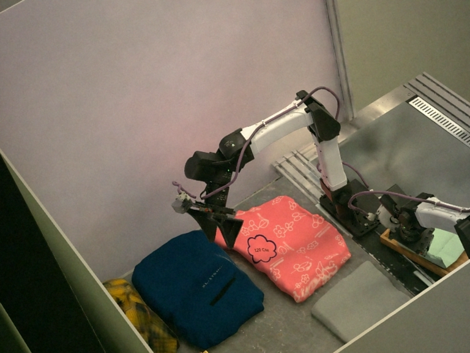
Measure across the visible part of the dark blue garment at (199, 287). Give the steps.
Real span ≈ 24.7 cm
Edge pixels: (165, 320), (230, 258)
Span in pixels = √((230 - 165)² + (320 - 258)²) = 90 px
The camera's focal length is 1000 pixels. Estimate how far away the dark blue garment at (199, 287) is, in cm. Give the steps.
Depth = focal length · real span / span in pixels = 1000 · 24.7 / 90 = 274.4 cm
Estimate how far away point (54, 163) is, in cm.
263.8
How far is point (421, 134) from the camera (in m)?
3.059
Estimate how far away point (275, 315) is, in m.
2.709
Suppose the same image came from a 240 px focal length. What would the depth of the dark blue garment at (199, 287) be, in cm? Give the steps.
Depth = focal length · real span / span in pixels = 240 · 24.7 / 90 = 65.9 cm
